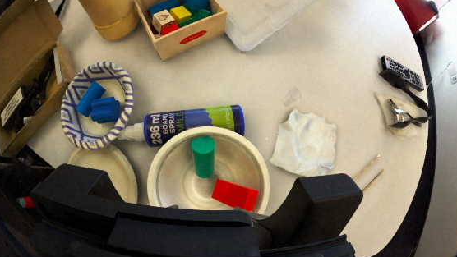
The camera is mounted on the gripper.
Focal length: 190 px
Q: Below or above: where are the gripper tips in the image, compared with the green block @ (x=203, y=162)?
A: below
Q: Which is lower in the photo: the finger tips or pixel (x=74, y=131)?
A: the finger tips
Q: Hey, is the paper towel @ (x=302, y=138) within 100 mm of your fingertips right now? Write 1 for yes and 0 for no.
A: 0
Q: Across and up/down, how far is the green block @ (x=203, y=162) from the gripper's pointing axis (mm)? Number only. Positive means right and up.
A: -6, -13
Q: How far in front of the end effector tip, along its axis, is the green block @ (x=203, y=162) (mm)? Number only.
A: 89
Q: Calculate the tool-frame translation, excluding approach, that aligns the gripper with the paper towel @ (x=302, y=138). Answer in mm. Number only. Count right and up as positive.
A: 155, -20
